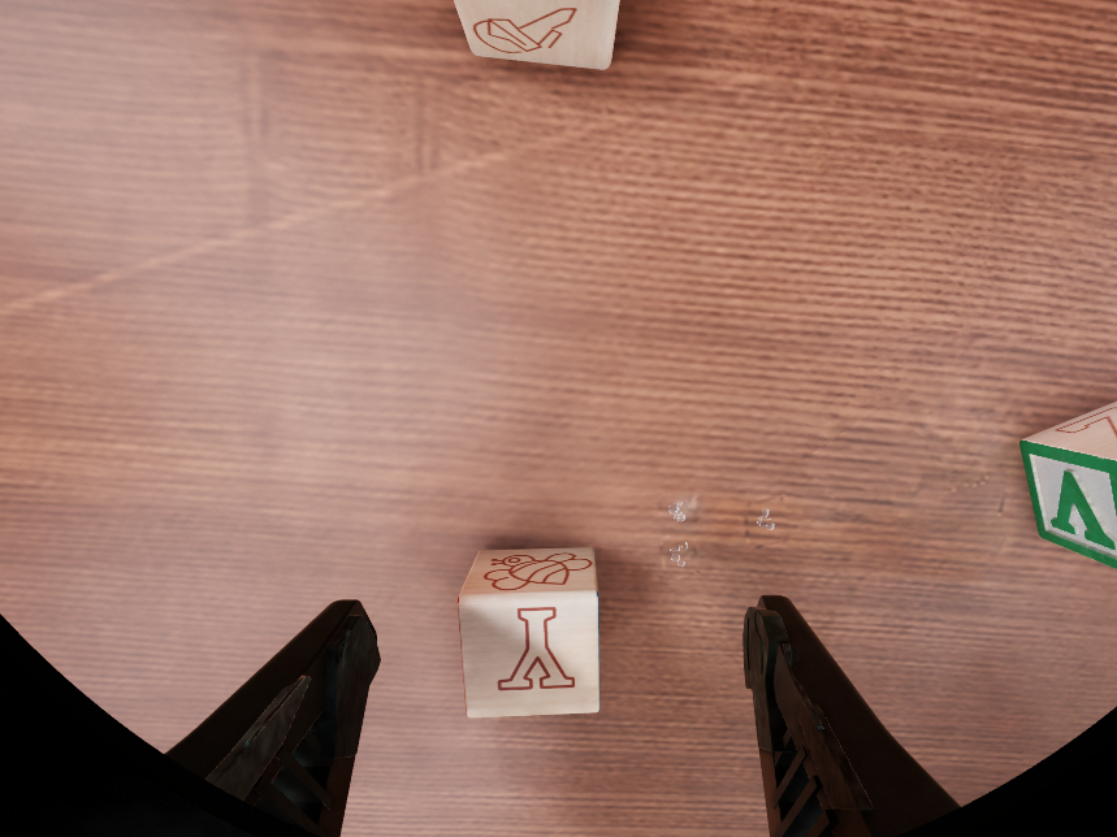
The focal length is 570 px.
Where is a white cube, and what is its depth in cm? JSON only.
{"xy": [528, 643], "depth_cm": 12.3}
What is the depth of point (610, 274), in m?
0.13
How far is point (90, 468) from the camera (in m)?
0.14
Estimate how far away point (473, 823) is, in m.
0.17
